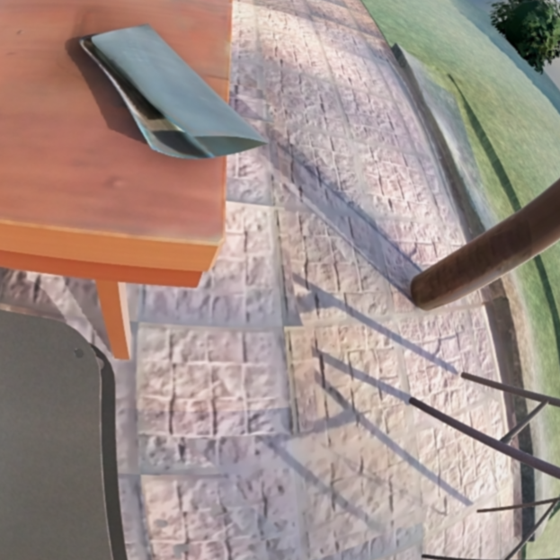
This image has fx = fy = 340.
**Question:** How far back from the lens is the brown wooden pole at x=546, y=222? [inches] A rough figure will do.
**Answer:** 25 inches.

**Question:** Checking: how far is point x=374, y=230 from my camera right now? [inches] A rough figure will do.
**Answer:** 47 inches.

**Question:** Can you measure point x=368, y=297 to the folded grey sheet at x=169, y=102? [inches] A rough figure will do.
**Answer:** 40 inches.

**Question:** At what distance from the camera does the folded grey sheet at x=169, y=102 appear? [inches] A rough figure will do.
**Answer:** 5 inches.

